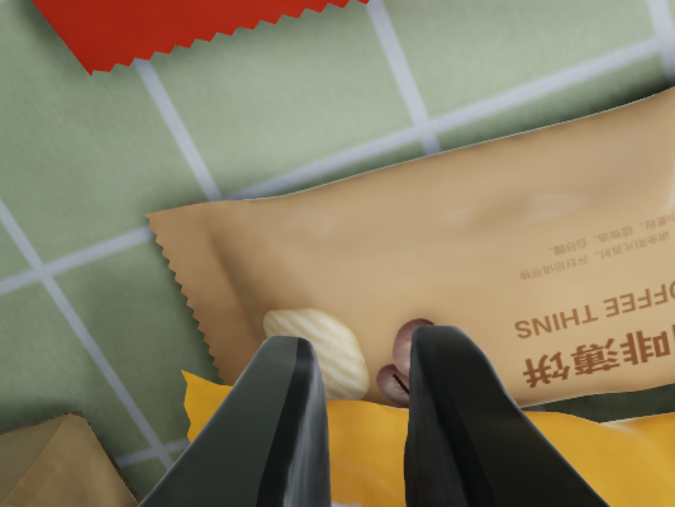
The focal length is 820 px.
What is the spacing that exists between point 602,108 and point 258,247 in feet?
0.20

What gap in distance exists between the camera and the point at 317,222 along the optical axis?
13.5 centimetres

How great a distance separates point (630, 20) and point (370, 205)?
0.160ft

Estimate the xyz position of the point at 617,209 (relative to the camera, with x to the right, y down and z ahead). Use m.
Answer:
(0.041, -0.006, 0.121)

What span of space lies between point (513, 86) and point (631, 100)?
0.74 inches

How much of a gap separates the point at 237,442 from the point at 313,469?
0.052ft

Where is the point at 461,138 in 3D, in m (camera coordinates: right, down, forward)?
(0.021, -0.019, 0.136)

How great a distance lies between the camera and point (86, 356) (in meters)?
0.17

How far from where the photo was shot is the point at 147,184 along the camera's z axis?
5.79 inches

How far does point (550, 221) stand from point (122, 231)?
7.8 centimetres

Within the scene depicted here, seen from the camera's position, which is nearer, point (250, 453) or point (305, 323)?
point (250, 453)

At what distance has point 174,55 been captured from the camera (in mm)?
135

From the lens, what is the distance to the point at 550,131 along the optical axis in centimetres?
12.6

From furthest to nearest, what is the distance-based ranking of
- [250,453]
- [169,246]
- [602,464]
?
[169,246] → [602,464] → [250,453]

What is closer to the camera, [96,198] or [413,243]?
[413,243]

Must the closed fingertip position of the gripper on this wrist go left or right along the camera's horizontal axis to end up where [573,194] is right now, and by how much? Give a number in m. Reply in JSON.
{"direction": "right", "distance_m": 0.033}

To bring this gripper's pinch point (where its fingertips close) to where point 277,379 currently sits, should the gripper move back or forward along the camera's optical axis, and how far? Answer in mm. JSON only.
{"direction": "back", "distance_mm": 20}

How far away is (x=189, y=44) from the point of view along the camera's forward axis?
11.4cm

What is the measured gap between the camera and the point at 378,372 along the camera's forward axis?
13.8 cm

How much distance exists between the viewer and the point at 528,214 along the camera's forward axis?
0.12 m

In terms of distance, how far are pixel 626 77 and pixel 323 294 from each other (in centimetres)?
5.9

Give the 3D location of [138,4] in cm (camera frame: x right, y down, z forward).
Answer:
(-2.7, -3.4, 11.1)

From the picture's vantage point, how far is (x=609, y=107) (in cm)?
13.1

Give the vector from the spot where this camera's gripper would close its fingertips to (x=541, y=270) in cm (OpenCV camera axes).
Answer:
(2.8, -1.6, 2.5)

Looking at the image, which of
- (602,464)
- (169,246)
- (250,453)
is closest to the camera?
(250,453)

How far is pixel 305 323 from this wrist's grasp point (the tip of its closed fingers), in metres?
0.04

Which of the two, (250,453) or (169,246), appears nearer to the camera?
(250,453)
